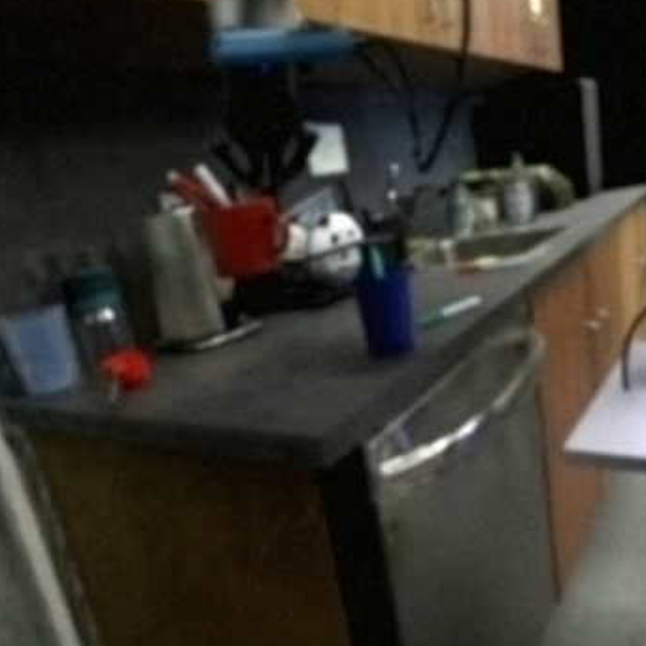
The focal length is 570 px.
<question>Determine whether the red cup at (242,238) is positioned at a distance of less than 1000 mm from the camera.</question>
<answer>yes</answer>
<question>Camera-to-point at (533,399) range? Tell me briefly.</question>
<answer>1148 mm, roughly.</answer>
<question>What's the depth to the point at (210,628)? Answer in a sentence.</question>
<answer>The depth is 755 mm.</answer>
<question>From the camera, how far is the translucent blue cup at (44,374)? Answer in a sentence.</question>
<answer>The depth is 832 mm.</answer>
<question>Estimate the extra distance from the camera to the point at (284,299) compared with the point at (170,263). Tell me briefly.</question>
<answer>243 mm farther.</answer>
<question>please estimate depth for the point at (293,420)
Answer in a sentence.</question>
<answer>That's 572 mm.</answer>
